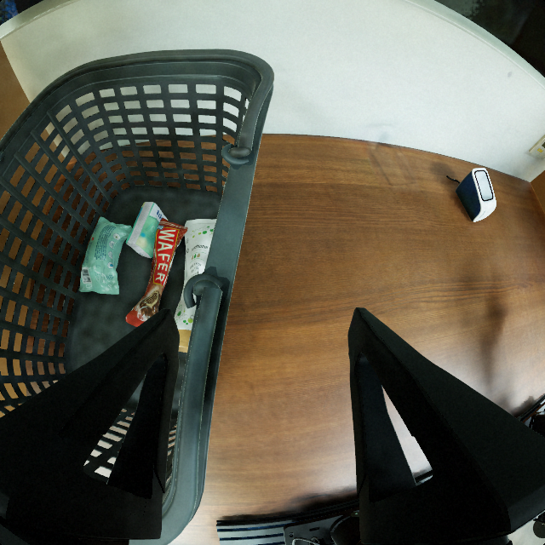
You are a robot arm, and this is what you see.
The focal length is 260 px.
Relative to the jaws, the side-to-side position of the mint green packet is 25.0 cm to the left.
The separation between the fingertips and pixel (x=48, y=107) measures 37.3 cm.
Distance from the claw tips to pixel (x=194, y=339) is estimated at 4.6 cm.
